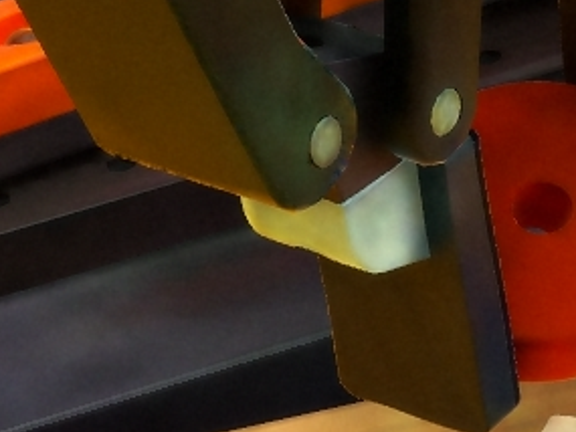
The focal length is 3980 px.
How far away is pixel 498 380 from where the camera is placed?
0.436 metres

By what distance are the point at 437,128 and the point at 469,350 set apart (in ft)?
0.102

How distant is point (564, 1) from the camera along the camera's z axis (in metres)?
0.461

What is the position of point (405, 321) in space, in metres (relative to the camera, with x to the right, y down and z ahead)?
(0.013, 0.012, 0.437)

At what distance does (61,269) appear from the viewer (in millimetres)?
748

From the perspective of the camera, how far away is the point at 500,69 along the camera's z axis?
30.33 inches

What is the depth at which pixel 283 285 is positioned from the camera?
2.418ft

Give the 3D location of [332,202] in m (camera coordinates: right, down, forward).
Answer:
(0.005, -0.001, 0.414)

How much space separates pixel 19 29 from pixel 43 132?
26 millimetres

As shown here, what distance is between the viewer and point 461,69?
41.3 centimetres

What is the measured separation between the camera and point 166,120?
0.397 metres

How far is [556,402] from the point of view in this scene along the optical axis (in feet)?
1.794

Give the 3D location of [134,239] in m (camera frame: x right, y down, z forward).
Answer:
(-0.029, 0.004, 0.750)

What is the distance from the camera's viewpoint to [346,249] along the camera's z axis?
417 mm
